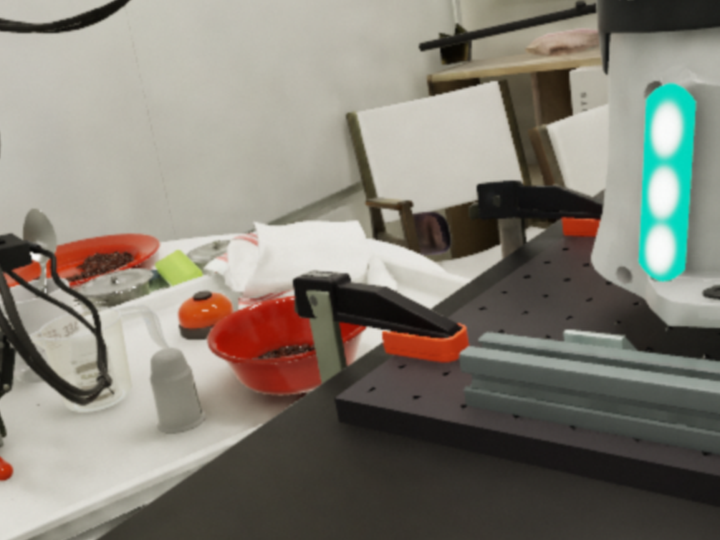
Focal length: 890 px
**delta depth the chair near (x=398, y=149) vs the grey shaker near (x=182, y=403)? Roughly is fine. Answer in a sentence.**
The distance from the camera to the chair near (x=398, y=149) exceeds that to the grey shaker near (x=182, y=403) by 1.6m.

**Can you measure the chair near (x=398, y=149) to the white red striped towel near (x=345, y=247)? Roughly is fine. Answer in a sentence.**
The estimated distance from the white red striped towel near (x=345, y=247) to the chair near (x=398, y=149) is 1.3m.

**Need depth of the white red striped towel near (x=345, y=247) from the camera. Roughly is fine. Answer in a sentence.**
In this image, the depth of the white red striped towel near (x=345, y=247) is roughly 1.1m.

